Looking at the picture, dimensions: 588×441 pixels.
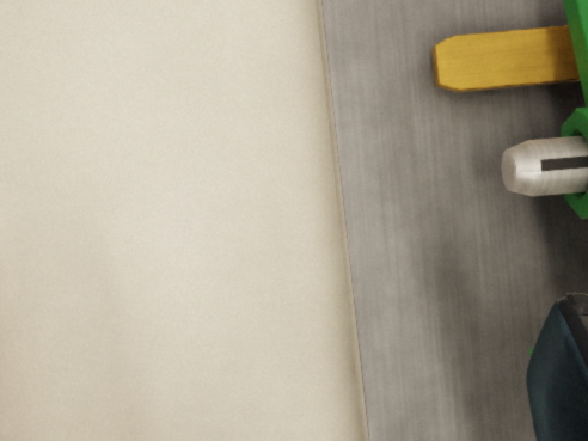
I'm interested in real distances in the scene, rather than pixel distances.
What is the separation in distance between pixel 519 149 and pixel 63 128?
0.384 feet

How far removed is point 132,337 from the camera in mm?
207

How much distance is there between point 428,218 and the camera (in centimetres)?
20.1

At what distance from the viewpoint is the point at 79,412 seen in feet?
0.67

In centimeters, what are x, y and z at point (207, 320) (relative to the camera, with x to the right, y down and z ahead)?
(-2.3, 2.7, 20.9)

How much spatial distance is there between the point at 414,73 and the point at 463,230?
0.138ft

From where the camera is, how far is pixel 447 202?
0.662 feet

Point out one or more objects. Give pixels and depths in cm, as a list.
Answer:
- shaft (520, 172): 16.3 cm

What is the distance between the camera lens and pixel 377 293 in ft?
0.66

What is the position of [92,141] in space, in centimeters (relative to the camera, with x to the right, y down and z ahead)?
(-5.4, -2.1, 20.8)

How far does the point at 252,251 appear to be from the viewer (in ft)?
0.69

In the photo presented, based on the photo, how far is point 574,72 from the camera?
19.8cm

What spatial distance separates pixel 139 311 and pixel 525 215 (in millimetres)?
104

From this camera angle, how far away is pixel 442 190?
7.95 inches

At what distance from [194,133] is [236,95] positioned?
15mm
